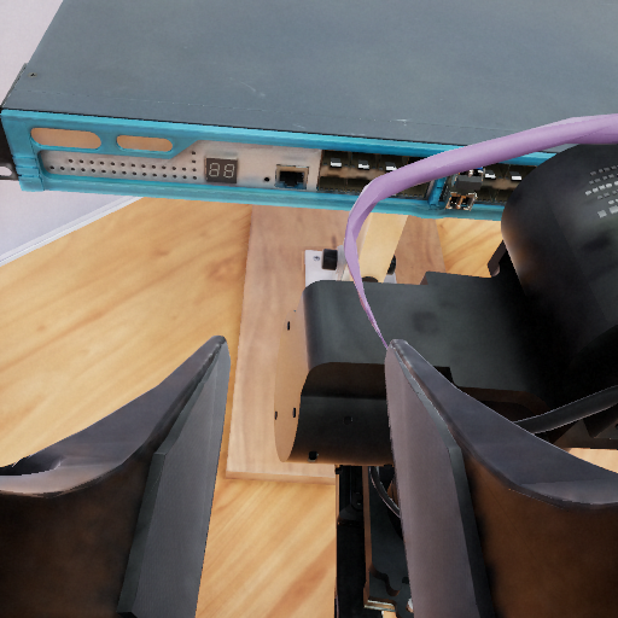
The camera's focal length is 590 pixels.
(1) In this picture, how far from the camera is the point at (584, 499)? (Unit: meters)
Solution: Approx. 0.055 m
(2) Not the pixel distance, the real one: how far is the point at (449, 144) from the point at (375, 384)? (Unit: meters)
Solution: Approx. 0.152 m
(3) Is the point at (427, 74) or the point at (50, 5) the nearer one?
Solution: The point at (427, 74)
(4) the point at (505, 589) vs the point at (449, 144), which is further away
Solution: The point at (449, 144)
